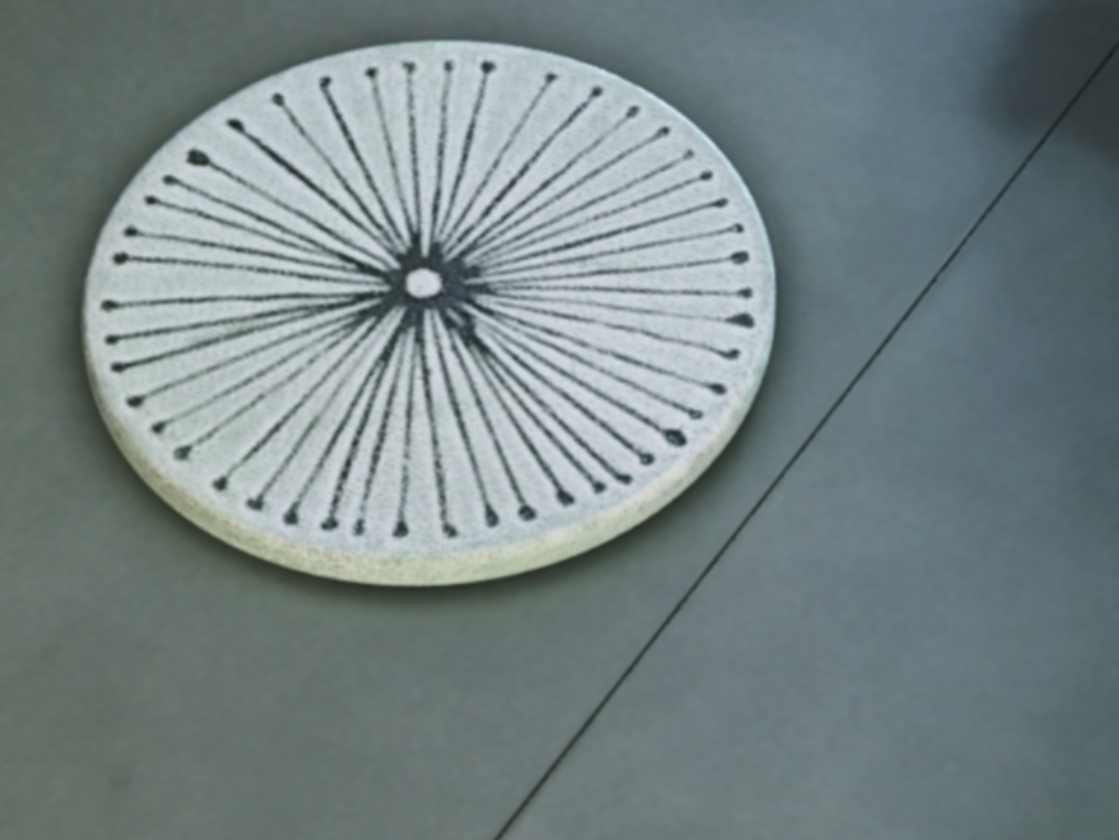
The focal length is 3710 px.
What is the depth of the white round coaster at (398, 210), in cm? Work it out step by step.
True span ~ 10.4 cm
Edges: (82, 313), (774, 313)
Span in pixels = 774 - 82 = 692 px
Distance = focal length * true span / span in pixels = 3710 * 10.4 / 692 = 55.8 cm
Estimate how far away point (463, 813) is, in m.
0.509
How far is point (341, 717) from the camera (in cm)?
52.0
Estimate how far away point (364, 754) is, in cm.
51.6
